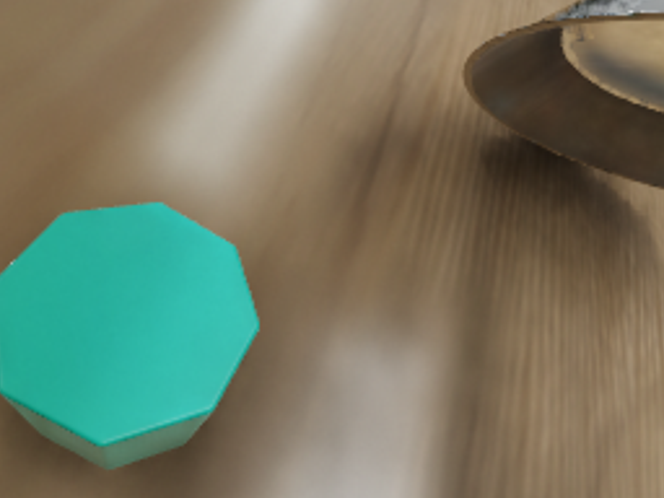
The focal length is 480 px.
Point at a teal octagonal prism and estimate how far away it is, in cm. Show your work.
Pixel: (97, 294)
Opposite edges: (48, 437), (181, 213)
Size in pixels = sqrt((181 - 48)^2 + (437 - 213)^2) = 261 px
Physical size ≈ 4.1 cm
Distance = focal length * physical size / size in pixels = 480 * 4.1 / 261 = 7.5 cm
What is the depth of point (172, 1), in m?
0.17
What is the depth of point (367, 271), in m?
0.14
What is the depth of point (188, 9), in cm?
16.8
